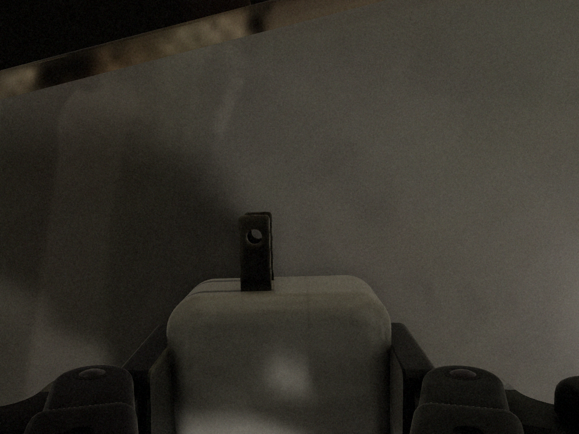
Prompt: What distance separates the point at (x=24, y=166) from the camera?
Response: 175 millimeters.

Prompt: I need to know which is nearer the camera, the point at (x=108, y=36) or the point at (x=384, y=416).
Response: The point at (x=384, y=416) is the nearer one.

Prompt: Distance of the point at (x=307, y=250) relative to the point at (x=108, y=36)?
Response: 855 millimeters

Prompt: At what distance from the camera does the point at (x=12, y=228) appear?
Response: That's 176 millimeters.

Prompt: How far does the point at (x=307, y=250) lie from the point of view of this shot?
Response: Around 175 millimeters.

